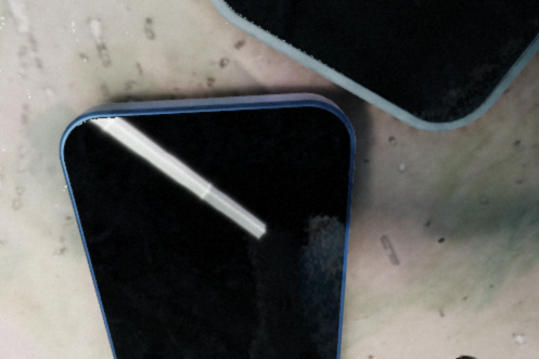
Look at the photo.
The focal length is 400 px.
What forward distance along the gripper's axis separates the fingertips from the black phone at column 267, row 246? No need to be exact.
1 inch
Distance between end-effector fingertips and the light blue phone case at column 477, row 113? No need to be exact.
3 inches
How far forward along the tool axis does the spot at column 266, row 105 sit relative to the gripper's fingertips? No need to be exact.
1 inch
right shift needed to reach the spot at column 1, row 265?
no
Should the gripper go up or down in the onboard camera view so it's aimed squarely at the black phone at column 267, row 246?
up
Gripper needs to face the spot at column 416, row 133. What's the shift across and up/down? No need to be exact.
right: 2 inches, then up: 2 inches
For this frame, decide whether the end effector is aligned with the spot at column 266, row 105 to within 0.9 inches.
no
